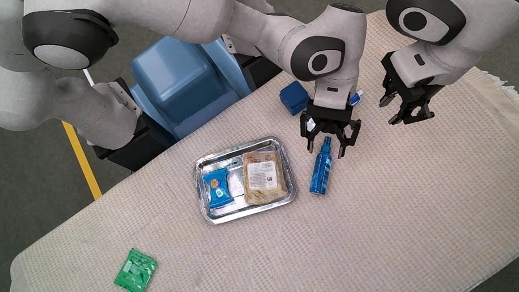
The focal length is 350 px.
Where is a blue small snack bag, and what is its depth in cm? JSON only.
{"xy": [223, 197], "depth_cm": 93.0}
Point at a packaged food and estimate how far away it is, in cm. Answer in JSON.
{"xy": [266, 180], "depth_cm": 89.2}
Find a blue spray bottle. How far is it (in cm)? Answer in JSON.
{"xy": [321, 160], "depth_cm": 88.8}
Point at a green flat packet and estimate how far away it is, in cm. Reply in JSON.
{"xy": [139, 278], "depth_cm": 90.9}
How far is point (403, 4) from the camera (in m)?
0.496
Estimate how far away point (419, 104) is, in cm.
65.6
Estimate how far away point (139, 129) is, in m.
1.029
